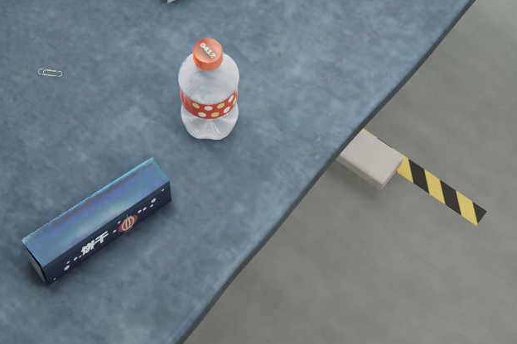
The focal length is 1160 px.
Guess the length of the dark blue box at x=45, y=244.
~16.8 centimetres

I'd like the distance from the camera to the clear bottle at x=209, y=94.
~118.1 centimetres

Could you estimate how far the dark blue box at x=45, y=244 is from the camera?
~116.0 centimetres

